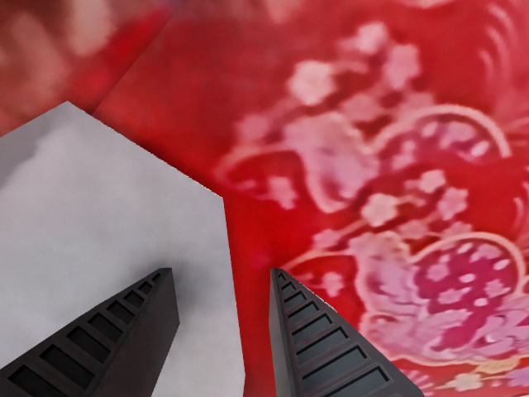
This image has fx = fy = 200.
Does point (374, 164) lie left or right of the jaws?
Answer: right
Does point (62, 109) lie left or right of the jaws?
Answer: left
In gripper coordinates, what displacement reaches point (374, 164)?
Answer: 5.8 cm right, 4.8 cm up, 1.6 cm forward
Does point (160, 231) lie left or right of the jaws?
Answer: left
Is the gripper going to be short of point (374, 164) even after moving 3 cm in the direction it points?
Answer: nope
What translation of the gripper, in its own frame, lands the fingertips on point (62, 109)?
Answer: 4.9 cm left, 6.7 cm up, 0.8 cm forward
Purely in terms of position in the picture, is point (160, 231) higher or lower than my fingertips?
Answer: higher
